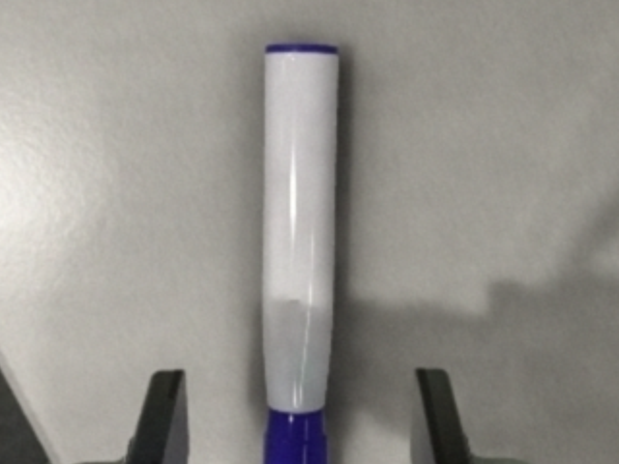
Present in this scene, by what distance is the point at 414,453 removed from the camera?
191 mm

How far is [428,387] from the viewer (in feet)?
0.60

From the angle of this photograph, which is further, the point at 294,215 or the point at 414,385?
the point at 294,215

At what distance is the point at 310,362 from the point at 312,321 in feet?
0.04

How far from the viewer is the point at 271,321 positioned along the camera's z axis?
248 mm

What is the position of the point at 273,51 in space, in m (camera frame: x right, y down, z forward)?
(-0.009, -0.046, 0.240)

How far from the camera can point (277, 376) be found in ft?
0.82

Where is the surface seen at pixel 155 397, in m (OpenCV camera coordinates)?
(-0.029, 0.031, 0.181)

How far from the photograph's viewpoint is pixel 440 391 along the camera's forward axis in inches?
7.19

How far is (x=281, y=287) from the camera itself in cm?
24.5

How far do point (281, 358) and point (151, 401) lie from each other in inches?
2.83

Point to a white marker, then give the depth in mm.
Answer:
(306, 72), 237 mm

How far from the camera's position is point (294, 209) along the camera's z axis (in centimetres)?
24.2

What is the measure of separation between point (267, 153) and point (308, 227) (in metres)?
0.02

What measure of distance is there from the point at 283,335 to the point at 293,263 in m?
0.02

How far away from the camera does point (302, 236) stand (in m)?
0.24
